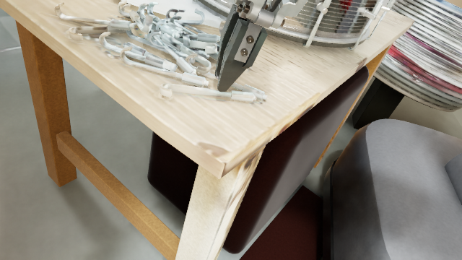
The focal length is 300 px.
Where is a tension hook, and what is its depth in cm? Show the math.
Position in the image: (237, 95)
Edges: (159, 89), (256, 99)
Apparent size = √((256 − 159)² + (99 − 89)²) = 98 px
True size ≈ 8.3 cm
Depth = focal length × true size / apparent size = 300 × 8.3 / 98 = 25.4 cm
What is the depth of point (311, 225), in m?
0.76
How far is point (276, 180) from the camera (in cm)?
48.8
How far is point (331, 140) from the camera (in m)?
0.86
